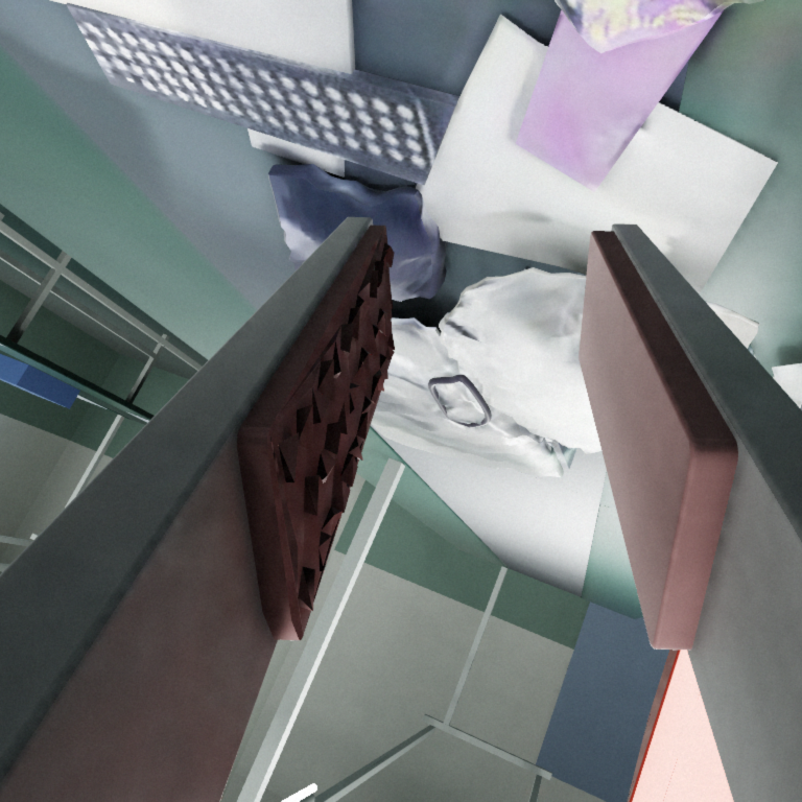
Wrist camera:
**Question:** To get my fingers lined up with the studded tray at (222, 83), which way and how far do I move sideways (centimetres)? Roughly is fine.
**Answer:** left by 18

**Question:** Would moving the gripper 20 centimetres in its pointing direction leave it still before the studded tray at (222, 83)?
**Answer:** yes

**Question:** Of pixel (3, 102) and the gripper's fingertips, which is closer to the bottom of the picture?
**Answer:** the gripper's fingertips

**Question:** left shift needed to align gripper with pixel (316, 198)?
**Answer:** yes

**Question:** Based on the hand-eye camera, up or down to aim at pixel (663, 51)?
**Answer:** up

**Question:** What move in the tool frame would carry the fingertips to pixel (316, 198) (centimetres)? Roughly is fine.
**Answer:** left by 13, down by 8 and forward by 42

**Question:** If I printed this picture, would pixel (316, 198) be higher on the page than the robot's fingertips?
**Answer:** yes

